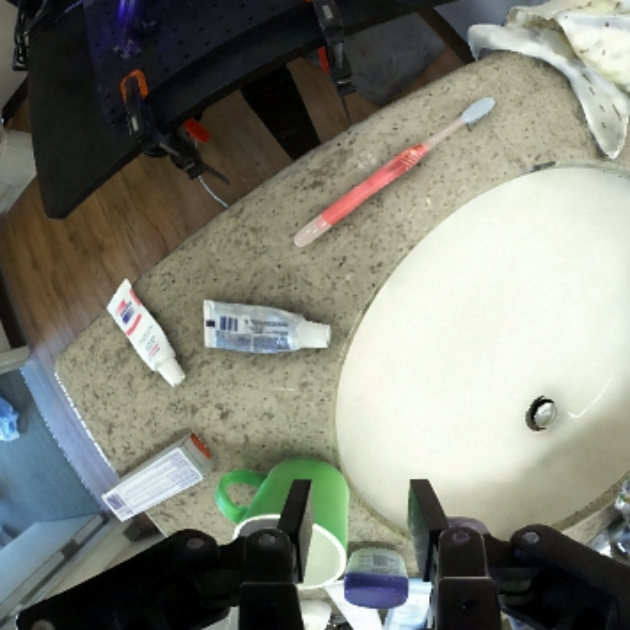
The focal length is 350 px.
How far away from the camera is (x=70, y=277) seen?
50.32 inches

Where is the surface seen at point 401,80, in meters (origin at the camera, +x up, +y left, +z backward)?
(0.781, -0.275, -0.976)

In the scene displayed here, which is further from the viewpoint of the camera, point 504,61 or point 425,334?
point 425,334

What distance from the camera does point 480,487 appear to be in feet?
1.231

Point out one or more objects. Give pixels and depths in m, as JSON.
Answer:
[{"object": "toothbrush", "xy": [300, 240], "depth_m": 0.248}, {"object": "toiletry bottle", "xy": [375, 574], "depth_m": 0.243}, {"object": "crumpled patterned cloth", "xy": [597, 29], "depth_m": 0.141}, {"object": "small tube", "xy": [268, 327], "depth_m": 0.255}]

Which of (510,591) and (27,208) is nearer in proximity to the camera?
(510,591)

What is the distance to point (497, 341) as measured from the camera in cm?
36.6

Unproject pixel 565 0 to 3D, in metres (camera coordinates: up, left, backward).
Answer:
(0.281, -0.217, -0.166)

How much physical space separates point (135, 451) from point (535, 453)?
47.5 centimetres

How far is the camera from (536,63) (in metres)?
0.205

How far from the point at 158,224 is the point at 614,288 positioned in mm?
1304

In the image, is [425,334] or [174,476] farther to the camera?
[425,334]

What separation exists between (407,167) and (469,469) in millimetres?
361

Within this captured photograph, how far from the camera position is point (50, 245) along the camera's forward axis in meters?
1.282

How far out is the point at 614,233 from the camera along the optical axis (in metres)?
0.286

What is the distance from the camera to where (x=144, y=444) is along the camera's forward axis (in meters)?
0.304

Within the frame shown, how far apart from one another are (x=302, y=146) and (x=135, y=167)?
83.7 centimetres

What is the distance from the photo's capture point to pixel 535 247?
0.331 m
